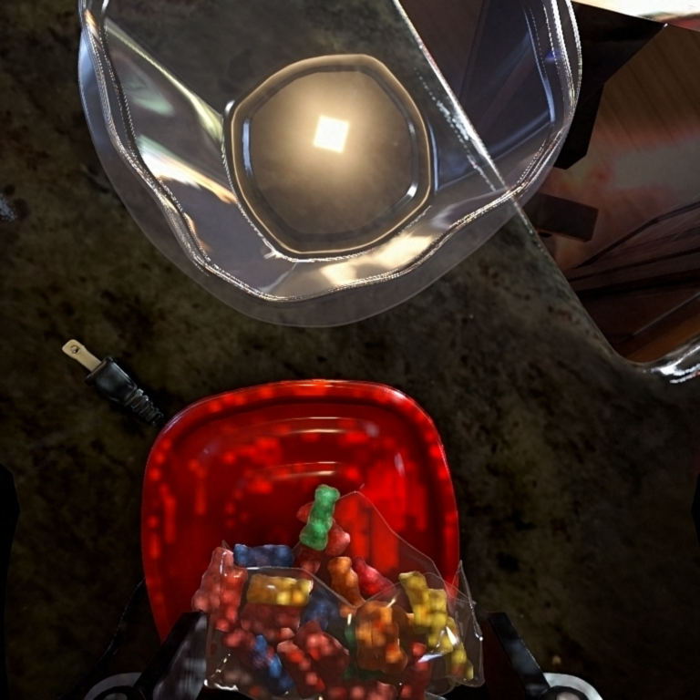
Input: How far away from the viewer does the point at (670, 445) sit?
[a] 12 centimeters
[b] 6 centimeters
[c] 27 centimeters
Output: [c] 27 centimeters
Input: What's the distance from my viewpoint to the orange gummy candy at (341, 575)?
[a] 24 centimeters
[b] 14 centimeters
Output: [a] 24 centimeters
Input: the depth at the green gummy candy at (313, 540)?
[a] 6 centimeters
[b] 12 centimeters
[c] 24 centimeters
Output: [c] 24 centimeters
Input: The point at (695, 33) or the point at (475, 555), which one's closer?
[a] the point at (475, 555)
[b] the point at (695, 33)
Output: [a] the point at (475, 555)
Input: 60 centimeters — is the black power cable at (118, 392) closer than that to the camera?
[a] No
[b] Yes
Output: [b] Yes
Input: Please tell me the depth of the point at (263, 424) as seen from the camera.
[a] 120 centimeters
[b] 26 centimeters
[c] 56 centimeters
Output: [b] 26 centimeters
